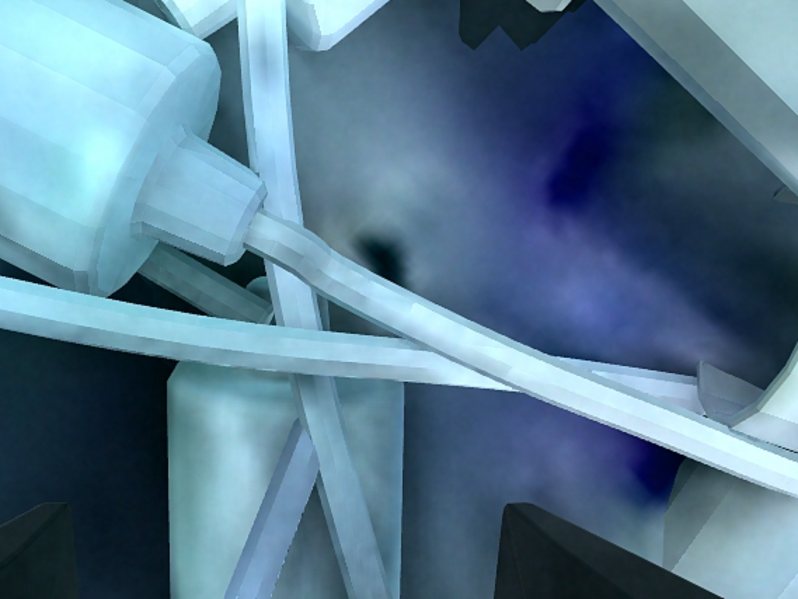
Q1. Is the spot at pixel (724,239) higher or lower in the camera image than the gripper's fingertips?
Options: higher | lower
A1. higher

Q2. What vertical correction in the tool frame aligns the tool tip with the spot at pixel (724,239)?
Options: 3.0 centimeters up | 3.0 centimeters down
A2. 3.0 centimeters up

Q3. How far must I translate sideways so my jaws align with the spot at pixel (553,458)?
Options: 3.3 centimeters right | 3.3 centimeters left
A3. 3.3 centimeters right

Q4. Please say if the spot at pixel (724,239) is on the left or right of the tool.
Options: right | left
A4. right

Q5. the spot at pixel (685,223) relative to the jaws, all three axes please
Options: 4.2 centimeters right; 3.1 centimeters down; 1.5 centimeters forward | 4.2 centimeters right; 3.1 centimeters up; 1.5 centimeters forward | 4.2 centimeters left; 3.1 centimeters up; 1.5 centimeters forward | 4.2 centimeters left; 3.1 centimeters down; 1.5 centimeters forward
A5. 4.2 centimeters right; 3.1 centimeters up; 1.5 centimeters forward

